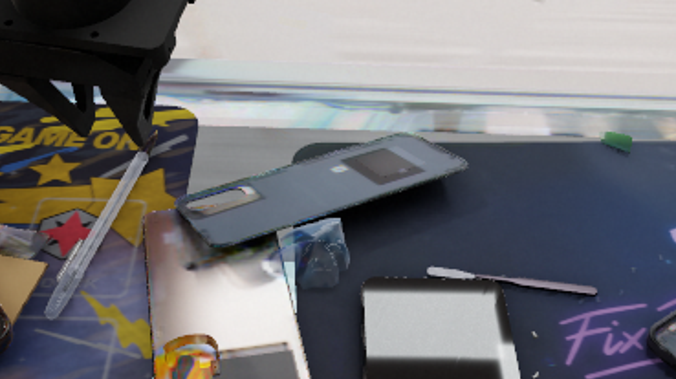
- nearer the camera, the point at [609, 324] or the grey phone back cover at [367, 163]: The point at [609, 324]
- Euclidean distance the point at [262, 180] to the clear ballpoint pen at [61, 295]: 0.138 metres
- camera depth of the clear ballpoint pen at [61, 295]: 0.459 metres
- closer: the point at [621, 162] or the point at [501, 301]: The point at [501, 301]
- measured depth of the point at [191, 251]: 0.496 metres
